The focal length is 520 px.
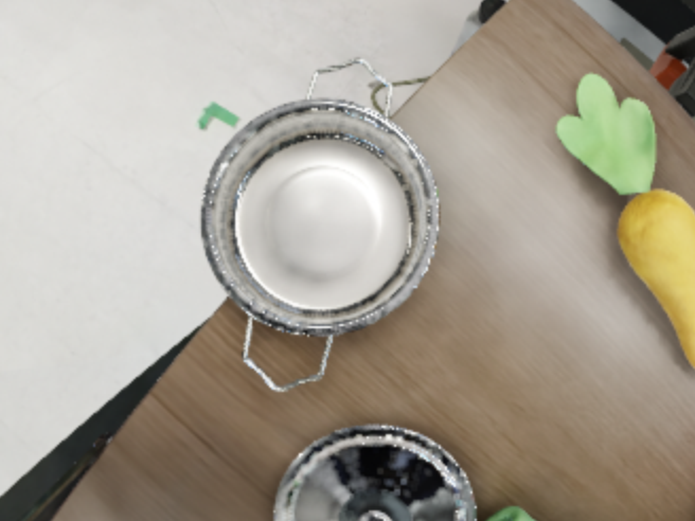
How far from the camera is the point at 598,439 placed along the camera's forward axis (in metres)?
0.235

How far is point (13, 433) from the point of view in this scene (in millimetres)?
939

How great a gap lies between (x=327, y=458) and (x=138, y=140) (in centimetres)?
90.6

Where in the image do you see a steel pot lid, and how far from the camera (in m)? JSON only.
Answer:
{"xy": [335, 507], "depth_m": 0.230}

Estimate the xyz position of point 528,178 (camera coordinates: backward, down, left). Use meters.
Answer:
(-0.242, -0.040, -0.088)

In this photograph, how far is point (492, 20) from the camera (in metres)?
0.246

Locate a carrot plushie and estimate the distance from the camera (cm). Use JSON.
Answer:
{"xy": [679, 259], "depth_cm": 20.5}

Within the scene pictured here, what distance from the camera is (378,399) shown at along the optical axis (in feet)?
0.780

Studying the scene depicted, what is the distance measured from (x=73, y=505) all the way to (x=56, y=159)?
36.84 inches

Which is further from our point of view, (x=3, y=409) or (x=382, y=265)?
(x=3, y=409)

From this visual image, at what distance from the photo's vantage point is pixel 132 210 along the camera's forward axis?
963mm

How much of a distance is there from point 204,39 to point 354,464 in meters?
0.978

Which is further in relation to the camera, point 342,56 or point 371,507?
point 342,56

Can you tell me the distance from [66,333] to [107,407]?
2.494 feet

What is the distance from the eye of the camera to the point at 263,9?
985 millimetres

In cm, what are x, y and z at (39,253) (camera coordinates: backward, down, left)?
(-96.1, -2.1, 64.6)

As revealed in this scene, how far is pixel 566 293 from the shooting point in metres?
0.239

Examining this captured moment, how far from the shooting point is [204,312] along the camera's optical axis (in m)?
0.950
